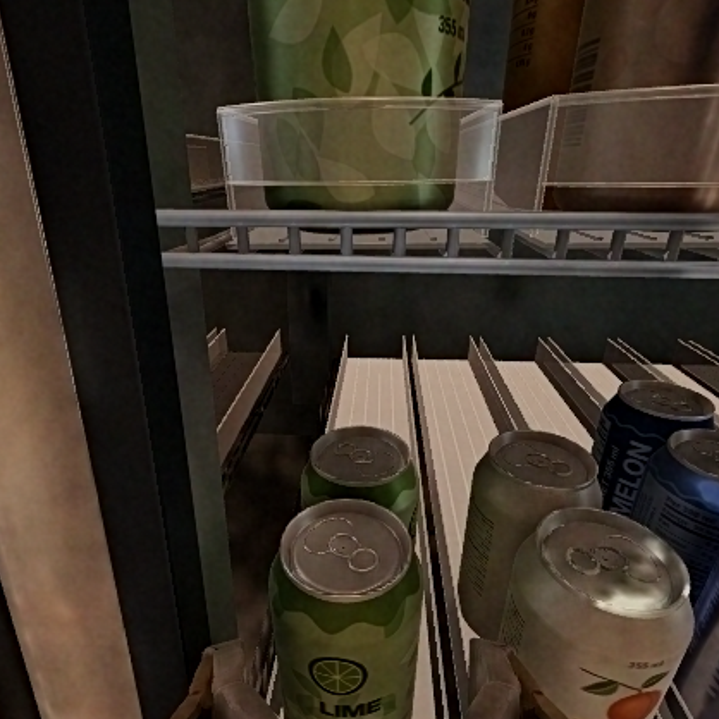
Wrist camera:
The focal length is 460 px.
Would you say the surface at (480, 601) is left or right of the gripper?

Easy: right.

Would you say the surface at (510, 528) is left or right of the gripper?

Easy: right.

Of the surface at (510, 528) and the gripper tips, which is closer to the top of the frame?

The surface at (510, 528) is closer to the top edge than the gripper tips.

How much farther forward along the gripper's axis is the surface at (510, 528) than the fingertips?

The surface at (510, 528): 4.7 centimetres.

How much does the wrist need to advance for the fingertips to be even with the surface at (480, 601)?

Approximately 8.3 centimetres.

